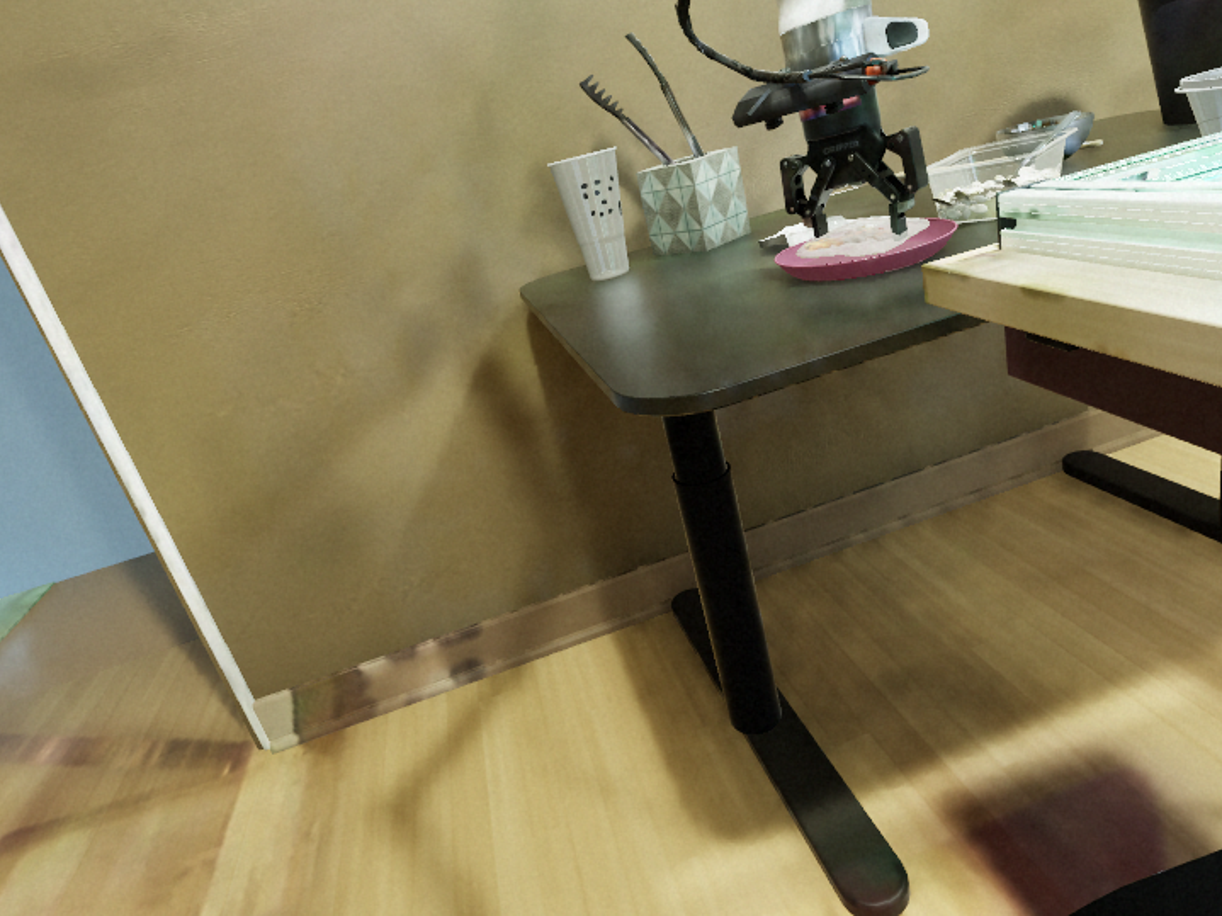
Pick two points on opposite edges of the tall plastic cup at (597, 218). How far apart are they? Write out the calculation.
True span ≈ 17.1 cm
Opposite edges: (581, 154), (613, 276)
Span in the image = √((613 − 581)² + (276 − 154)²) = 126 px
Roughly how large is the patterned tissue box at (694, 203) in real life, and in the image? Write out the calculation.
True span ≈ 15.5 cm
Opposite edges: (644, 214), (744, 194)
Span in the image = √((744 − 644)² + (214 − 194)²) = 102 px
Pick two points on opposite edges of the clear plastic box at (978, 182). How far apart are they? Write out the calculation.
True span ≈ 16.0 cm
Opposite edges: (933, 192), (1061, 166)
Span in the image = √((1061 − 933)² + (192 − 166)²) = 131 px
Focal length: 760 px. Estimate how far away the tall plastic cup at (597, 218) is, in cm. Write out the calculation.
Distance from the camera = focal length × true span ÷ span in the image = 760 × 17.1 ÷ 126 = 103.1 cm
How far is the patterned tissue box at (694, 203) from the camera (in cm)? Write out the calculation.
Distance from the camera = focal length × true span ÷ span in the image = 760 × 15.5 ÷ 102 = 115.5 cm
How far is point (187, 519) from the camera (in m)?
1.272
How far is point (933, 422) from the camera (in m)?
1.568
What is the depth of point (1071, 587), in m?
1.306
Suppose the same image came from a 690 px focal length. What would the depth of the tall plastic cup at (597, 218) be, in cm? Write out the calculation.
Distance from the camera = focal length × true span ÷ span in the image = 690 × 17.1 ÷ 126 = 93.6 cm
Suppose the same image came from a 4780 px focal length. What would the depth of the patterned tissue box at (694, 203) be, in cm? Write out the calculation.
Distance from the camera = focal length × true span ÷ span in the image = 4780 × 15.5 ÷ 102 = 726.4 cm
